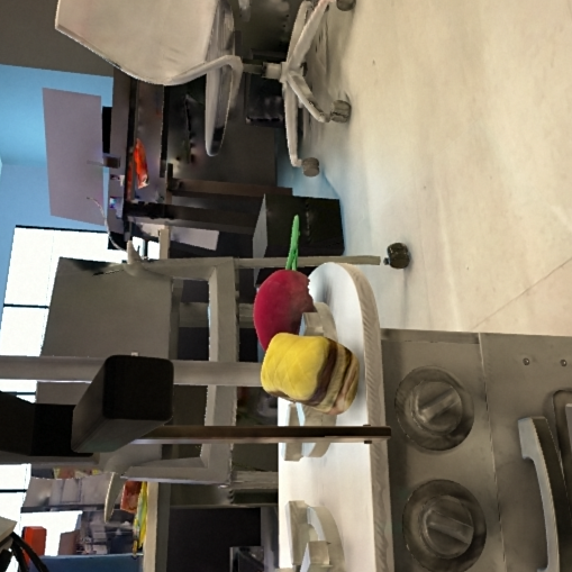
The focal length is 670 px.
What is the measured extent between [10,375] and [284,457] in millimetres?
285

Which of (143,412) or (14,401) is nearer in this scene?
(143,412)

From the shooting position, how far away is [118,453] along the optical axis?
137.7 centimetres

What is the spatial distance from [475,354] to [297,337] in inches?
5.14

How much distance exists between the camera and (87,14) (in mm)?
1995

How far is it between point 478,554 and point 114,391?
351 millimetres

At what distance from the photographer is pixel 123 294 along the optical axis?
146.9 cm

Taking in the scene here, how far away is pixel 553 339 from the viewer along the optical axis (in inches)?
19.54

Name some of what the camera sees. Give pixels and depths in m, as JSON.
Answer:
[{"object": "light grey chair", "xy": [190, 55], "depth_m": 2.102}, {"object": "yellow plush toy", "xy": [299, 365], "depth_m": 0.450}, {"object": "stove knob", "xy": [443, 533], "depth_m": 0.426}]

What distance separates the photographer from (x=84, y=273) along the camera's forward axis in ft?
4.79

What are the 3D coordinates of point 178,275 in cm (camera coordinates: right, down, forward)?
(-24.7, -2.3, 153.3)

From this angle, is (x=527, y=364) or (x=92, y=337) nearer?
(x=527, y=364)

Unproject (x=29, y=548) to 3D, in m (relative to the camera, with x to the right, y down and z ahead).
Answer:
(-0.191, 0.196, 0.503)

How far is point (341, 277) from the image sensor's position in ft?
1.72

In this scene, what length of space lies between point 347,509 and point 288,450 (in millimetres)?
104

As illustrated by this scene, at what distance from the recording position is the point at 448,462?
1.475 feet

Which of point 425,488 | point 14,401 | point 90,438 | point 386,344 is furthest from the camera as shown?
point 386,344

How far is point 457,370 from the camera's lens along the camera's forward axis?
1.553 ft
